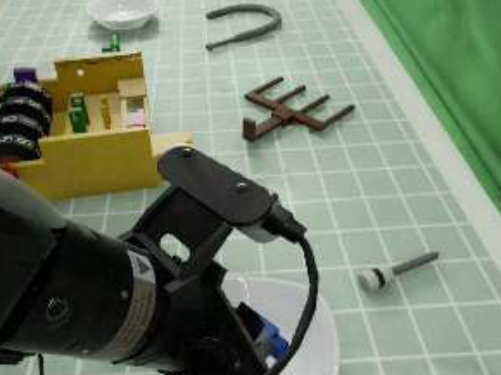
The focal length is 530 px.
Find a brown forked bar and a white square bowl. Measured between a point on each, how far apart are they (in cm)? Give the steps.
Brown forked bar: pixel (249, 128), depth ≈ 62.6 cm
White square bowl: pixel (123, 16), depth ≈ 96.6 cm
Difference across the image ≈ 32.0 cm
Depth difference = 96.6 - 62.6 = 34.0 cm
Distance = sqrt(difference across the image^2 + depth difference^2) = sqrt(32.0^2 + 34.0^2) = 46.7 cm
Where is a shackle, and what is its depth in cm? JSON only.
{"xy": [275, 23], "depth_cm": 89.1}
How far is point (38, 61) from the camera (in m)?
0.853
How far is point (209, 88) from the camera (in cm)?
75.6
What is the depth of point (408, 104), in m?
0.701
